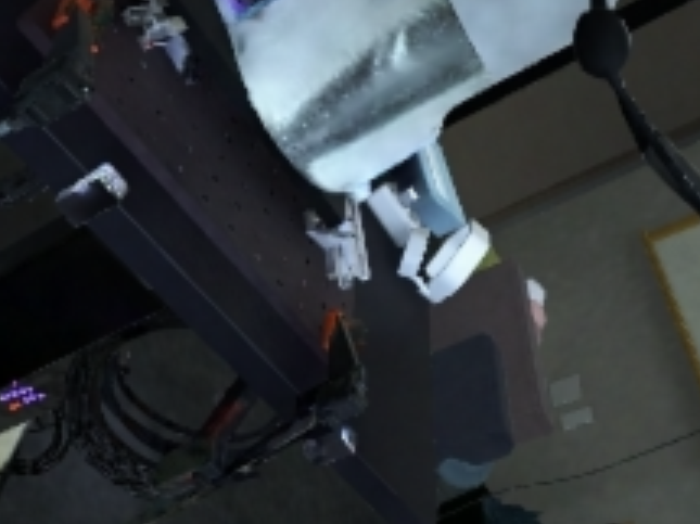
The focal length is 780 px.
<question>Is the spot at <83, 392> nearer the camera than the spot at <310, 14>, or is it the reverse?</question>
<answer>the spot at <310, 14></answer>
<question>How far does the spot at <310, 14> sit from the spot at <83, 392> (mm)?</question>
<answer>approx. 391 mm</answer>
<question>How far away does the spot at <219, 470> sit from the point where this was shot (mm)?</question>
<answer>approx. 507 mm</answer>
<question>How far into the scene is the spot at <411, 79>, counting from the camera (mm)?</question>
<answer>approx. 515 mm</answer>
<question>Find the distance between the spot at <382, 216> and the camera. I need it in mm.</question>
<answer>approx. 765 mm</answer>
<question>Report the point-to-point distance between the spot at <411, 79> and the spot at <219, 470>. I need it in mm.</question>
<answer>approx. 282 mm</answer>
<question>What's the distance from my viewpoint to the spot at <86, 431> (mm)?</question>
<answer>approx. 752 mm</answer>
